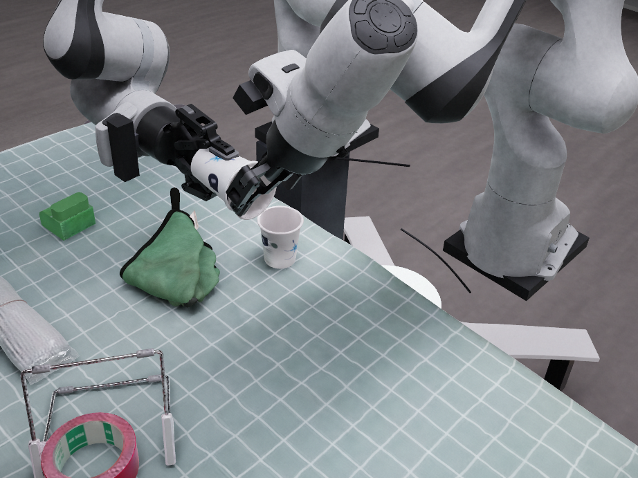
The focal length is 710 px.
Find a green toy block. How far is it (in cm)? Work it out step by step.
Location: (70, 224)
Endpoints: (46, 228), (91, 206)
Size in pixels = √((91 - 46)² + (228 - 206)²) = 50 px
Physical size ≈ 8.4 cm
Depth = focal length · physical size / size in pixels = 710 · 8.4 / 50 = 119.3 cm
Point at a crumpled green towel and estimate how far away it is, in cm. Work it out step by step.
Location: (168, 251)
Endpoints: (152, 235), (218, 277)
Size in pixels = √((218 - 152)² + (277 - 235)²) = 78 px
Physical size ≈ 13.1 cm
Depth = focal length · physical size / size in pixels = 710 · 13.1 / 78 = 119.2 cm
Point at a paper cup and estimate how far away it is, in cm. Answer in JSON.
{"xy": [206, 164], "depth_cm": 94.2}
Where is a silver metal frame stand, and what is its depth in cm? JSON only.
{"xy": [169, 430], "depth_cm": 83.8}
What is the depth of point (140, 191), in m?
1.310
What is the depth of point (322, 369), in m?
0.993
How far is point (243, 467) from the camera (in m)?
0.863
